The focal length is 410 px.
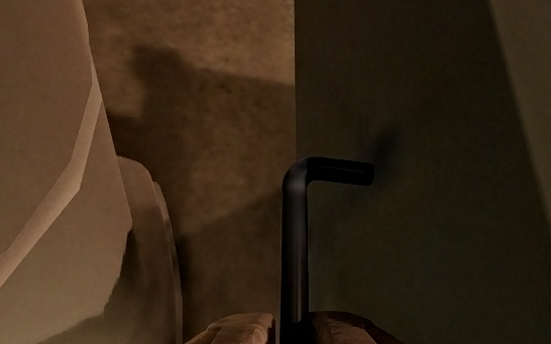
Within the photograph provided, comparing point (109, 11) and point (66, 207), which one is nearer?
point (66, 207)

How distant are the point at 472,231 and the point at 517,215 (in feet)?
0.037

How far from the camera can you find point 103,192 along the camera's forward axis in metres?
0.145

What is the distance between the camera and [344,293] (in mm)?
135

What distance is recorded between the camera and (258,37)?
1.009 m

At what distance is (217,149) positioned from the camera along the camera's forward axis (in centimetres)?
85.5

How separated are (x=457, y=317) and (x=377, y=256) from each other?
1.41 inches

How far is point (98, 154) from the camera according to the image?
0.426ft

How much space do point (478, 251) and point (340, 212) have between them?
0.231 feet

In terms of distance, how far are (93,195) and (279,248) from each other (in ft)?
2.260

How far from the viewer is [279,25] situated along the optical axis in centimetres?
104.3

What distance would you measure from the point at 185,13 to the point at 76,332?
3.017 feet

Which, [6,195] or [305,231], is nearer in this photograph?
[6,195]

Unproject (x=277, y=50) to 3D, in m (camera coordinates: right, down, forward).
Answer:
(0.004, -0.298, 1.007)

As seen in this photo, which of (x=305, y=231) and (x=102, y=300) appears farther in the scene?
(x=102, y=300)

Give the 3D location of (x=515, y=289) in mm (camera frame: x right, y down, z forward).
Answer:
(41, 20, 68)

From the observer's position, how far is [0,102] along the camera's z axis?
0.227 ft

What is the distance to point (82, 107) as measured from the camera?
109 millimetres

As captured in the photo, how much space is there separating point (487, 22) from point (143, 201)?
492 mm

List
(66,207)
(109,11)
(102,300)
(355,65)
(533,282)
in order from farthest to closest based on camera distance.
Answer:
(109,11), (102,300), (355,65), (66,207), (533,282)

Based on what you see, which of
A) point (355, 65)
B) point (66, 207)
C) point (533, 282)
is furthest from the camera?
point (355, 65)

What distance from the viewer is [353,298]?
0.418 feet

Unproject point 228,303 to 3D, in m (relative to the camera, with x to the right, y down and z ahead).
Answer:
(-0.085, 0.237, 0.735)
